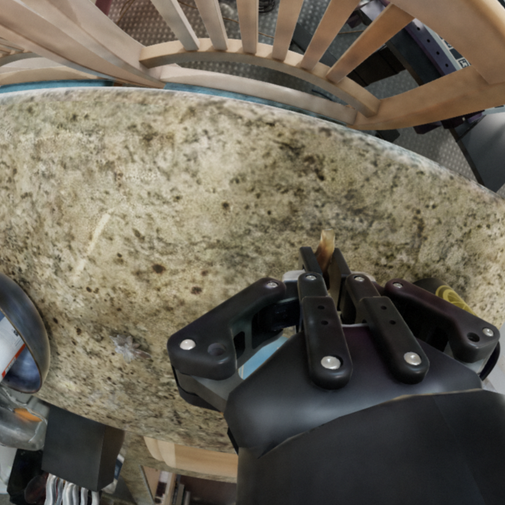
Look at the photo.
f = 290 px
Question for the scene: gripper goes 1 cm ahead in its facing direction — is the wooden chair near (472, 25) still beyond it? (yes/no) Yes.
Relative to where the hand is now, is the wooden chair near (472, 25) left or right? Right.
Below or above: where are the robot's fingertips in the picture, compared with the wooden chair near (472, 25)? Below.
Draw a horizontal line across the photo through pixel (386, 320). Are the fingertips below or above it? Above.
